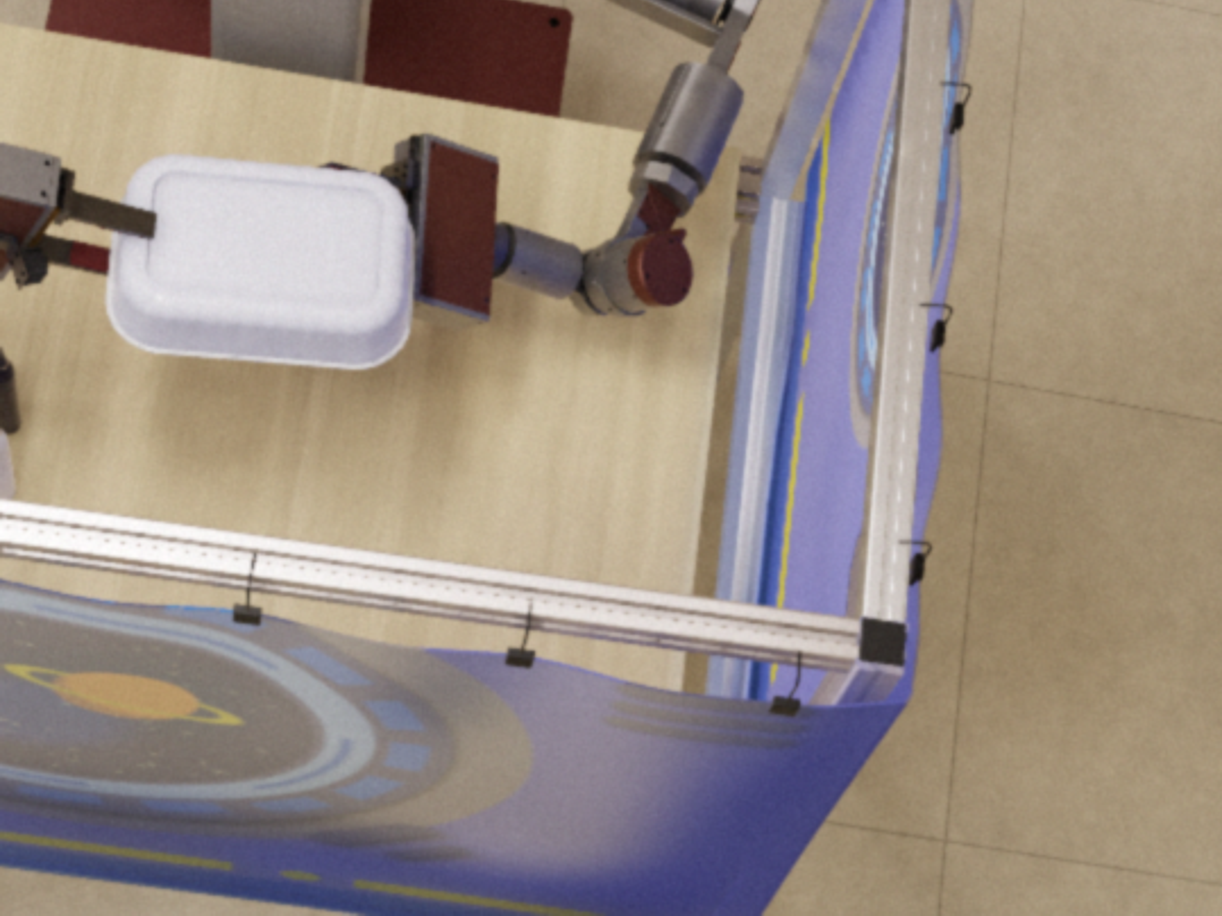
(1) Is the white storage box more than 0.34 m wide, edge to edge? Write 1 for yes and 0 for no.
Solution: 0
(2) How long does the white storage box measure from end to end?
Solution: 0.24 m
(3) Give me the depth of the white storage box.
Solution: 2.41 m
